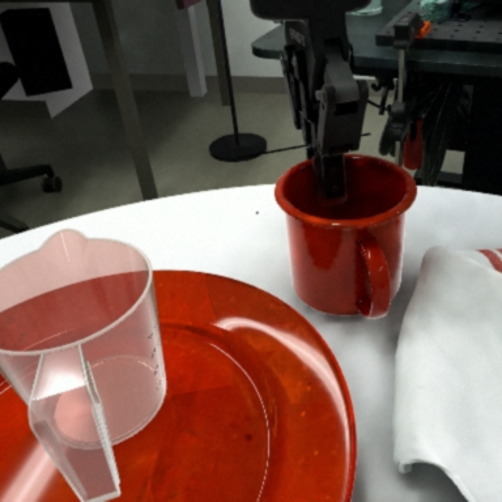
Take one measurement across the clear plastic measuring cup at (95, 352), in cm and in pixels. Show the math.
Actual span ≈ 10.7 cm
Opposite edges: (31, 251), (142, 427)
Apparent span = √((142 - 31)² + (427 - 251)²) = 208 px
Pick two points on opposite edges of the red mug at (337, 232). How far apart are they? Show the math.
Actual span ≈ 11.3 cm
Opposite edges: (323, 312), (352, 154)
Apparent span = √((352 - 323)² + (312 - 154)²) = 161 px
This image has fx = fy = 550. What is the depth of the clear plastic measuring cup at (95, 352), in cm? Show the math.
Depth = focal length · actual span / apparent span = 550 · 10.7 / 208 = 28.3 cm
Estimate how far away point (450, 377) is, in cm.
30.3
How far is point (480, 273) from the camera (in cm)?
33.1
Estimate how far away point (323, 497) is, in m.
0.237
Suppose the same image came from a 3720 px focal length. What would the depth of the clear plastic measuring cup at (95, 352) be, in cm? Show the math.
Depth = focal length · actual span / apparent span = 3720 · 10.7 / 208 = 191.4 cm
